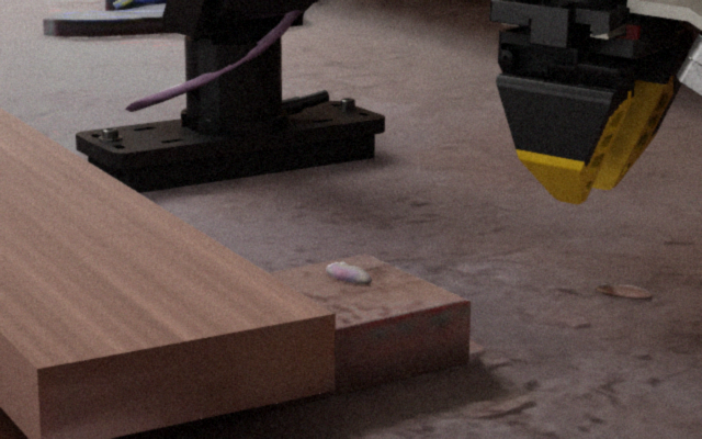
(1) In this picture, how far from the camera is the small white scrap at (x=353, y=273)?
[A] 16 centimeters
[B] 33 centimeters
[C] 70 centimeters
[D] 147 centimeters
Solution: [C] 70 centimeters
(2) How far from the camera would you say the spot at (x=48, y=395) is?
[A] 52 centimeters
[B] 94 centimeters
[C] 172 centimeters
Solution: [A] 52 centimeters
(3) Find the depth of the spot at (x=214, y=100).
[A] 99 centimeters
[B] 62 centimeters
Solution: [A] 99 centimeters
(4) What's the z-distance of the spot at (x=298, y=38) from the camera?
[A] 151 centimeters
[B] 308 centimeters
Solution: [A] 151 centimeters
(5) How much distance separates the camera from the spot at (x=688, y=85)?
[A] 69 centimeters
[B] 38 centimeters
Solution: [A] 69 centimeters
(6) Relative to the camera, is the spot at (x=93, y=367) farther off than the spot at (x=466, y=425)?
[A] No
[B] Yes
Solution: [A] No
